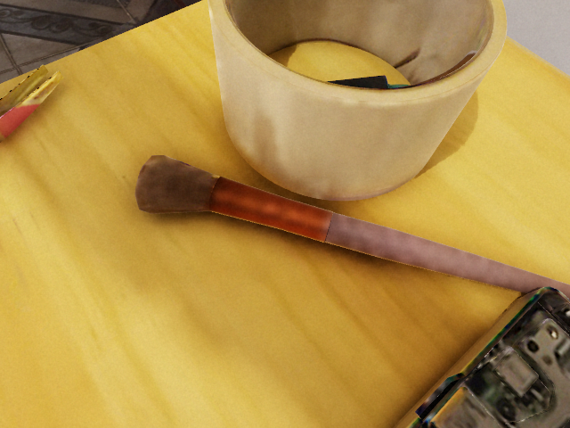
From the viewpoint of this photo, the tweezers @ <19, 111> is 13.6cm away.
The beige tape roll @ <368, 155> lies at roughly 10.3cm from the camera.
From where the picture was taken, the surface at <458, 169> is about 13.5cm away.
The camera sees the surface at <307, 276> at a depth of 11.4cm.
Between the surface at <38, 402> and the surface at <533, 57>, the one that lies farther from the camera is the surface at <533, 57>.
